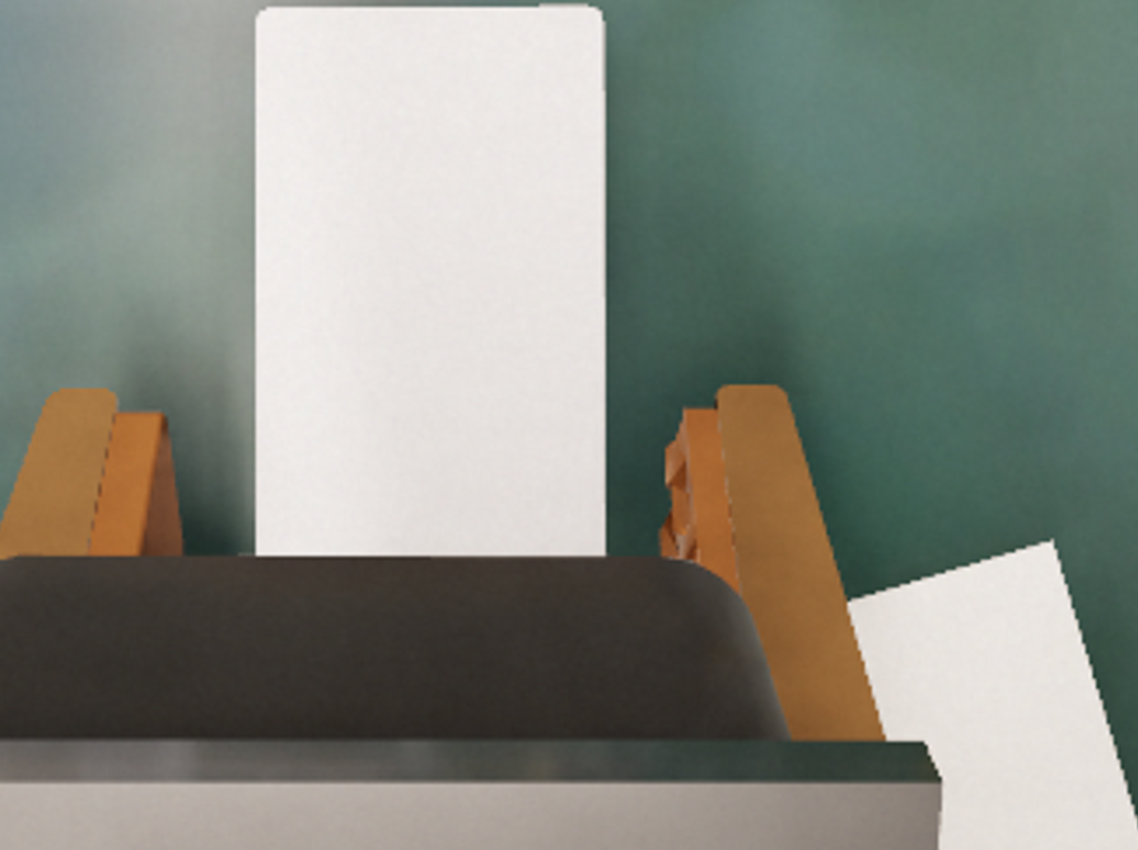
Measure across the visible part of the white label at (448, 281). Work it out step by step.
True size: about 2.4 cm
Opposite edges: (256, 281), (601, 281)
Size in pixels = 601 - 256 = 345 px
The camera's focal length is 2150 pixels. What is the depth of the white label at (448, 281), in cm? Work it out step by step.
Distance = focal length * true size / size in pixels = 2150 * 2.4 / 345 = 15.0 cm
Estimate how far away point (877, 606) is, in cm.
14.8
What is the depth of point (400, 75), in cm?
14.8
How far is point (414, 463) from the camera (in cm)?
14.8
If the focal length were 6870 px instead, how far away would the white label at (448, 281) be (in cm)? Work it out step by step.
Distance = focal length * true size / size in pixels = 6870 * 2.4 / 345 = 47.8 cm
